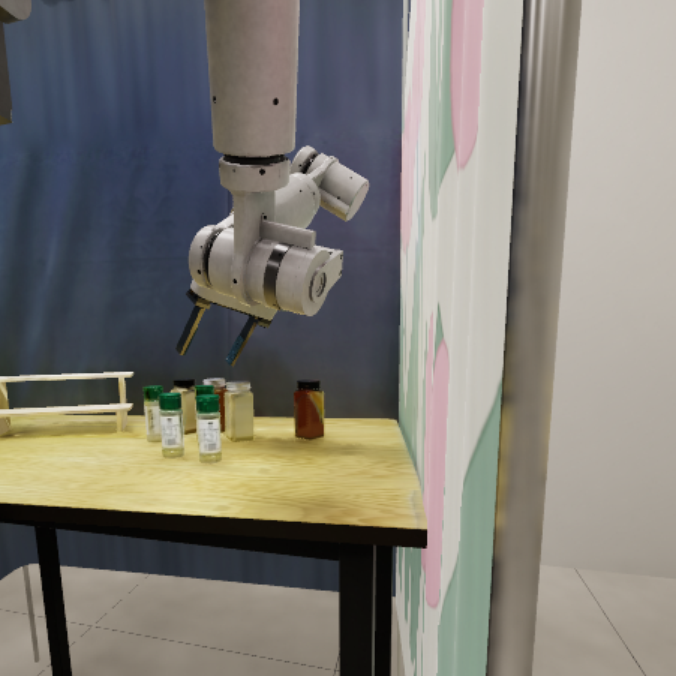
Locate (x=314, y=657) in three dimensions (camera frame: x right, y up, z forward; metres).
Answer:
(-0.099, -0.952, 1.212)

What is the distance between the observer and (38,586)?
57.92 inches

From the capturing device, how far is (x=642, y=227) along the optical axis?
1.87 metres

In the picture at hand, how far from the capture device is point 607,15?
190.0cm

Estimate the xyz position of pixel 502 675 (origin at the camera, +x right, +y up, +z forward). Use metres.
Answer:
(0.051, -0.116, 0.148)

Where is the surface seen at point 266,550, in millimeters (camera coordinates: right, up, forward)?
(-94, -253, 488)

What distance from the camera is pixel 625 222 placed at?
187.4 centimetres

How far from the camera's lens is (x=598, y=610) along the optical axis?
1563 millimetres

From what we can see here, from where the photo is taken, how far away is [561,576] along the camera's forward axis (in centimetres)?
178.7

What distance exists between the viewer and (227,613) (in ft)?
4.56

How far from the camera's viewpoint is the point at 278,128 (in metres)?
0.42

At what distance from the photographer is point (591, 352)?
1.87 metres
